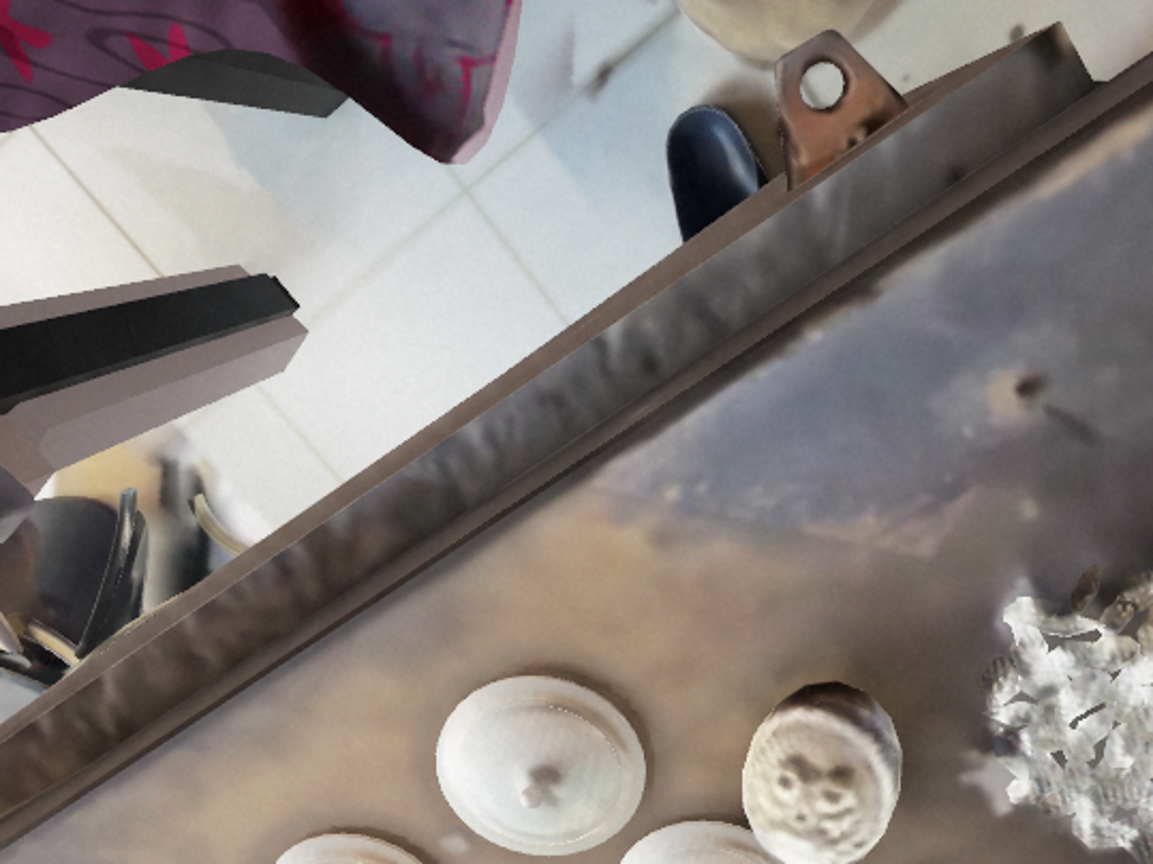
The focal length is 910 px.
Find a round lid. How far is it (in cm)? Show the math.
Pixel: (520, 741)
Opposite edges: (436, 765), (645, 765)
Span in pixels = 645 − 436 = 209 px
Actual span ≈ 2.9 cm
Distance from the camera = focal length × actual span / span in pixels = 910 × 2.9 / 209 = 12.6 cm
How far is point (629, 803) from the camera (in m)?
0.126
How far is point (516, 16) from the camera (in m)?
0.409
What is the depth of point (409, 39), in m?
0.401
